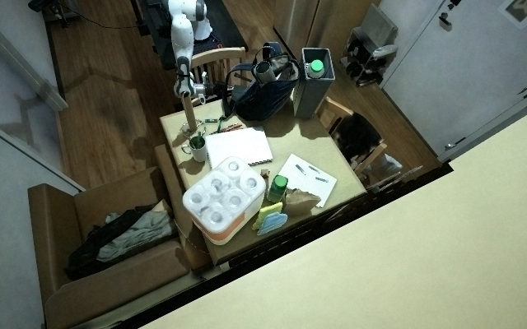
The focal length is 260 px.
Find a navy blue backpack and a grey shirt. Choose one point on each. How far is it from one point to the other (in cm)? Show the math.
Navy blue backpack: at (264, 104), depth ≈ 143.5 cm
Grey shirt: at (156, 223), depth ≈ 149.9 cm
Offset in the image plane ≈ 90.3 cm
Depth offset = 149.9 − 143.5 = 6.4 cm
Total distance = √(offset in the image plane² + depth offset²) = √(90.3² + 6.4²) = 90.5 cm
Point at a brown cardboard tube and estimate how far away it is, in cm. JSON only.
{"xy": [193, 127], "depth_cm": 148.9}
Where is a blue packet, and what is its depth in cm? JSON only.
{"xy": [276, 218], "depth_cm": 116.3}
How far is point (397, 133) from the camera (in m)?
2.65
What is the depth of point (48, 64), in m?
2.35
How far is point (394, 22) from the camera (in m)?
2.49
